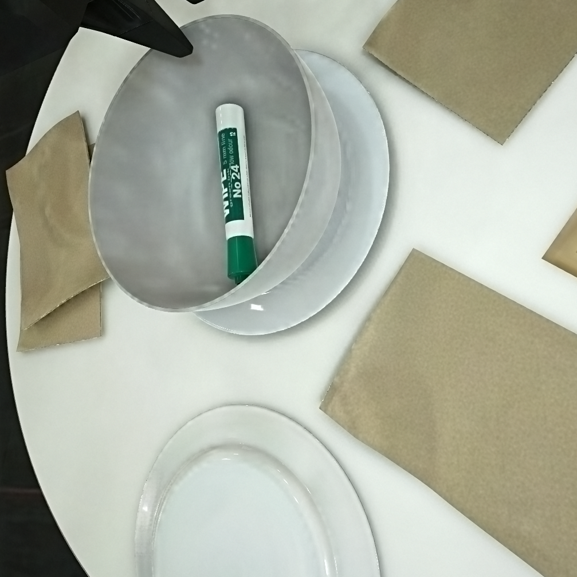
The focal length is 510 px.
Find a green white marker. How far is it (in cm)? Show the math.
Position in the image: (235, 121)
Opposite edges: (220, 172), (248, 170)
Size in the image = √((248 - 220)² + (172 - 170)²) = 28 px
Physical size ≈ 1.8 cm
Depth = focal length × physical size / size in the image = 510 × 1.8 / 28 = 32.8 cm
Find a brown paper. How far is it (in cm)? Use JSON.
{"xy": [517, 7], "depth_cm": 27.9}
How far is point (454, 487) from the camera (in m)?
0.260
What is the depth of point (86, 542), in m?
0.384
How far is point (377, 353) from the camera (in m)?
0.287
